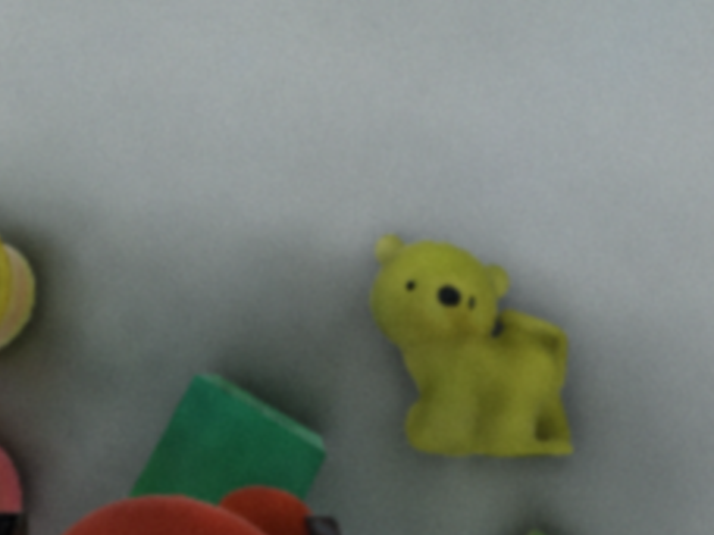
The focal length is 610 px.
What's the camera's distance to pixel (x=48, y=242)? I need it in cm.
About 27.0cm
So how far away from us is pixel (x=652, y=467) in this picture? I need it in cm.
About 28.6cm
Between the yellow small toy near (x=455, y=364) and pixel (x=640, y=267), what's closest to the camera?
The yellow small toy near (x=455, y=364)
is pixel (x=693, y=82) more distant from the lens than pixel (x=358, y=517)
Yep
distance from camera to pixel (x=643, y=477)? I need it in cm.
About 28.6cm
